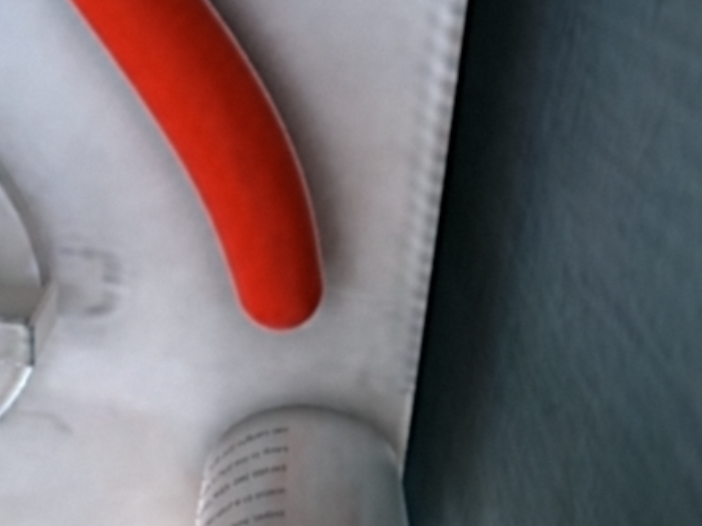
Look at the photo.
Determine whether the spot at (448, 281) is positioned farther from the camera than the spot at (413, 211). Answer yes or no.
yes
From this vantage point, how far off is the red sausage at (275, 292)?
18.1 cm
how far away is the spot at (187, 514) from the camera in this shot
24.8 cm
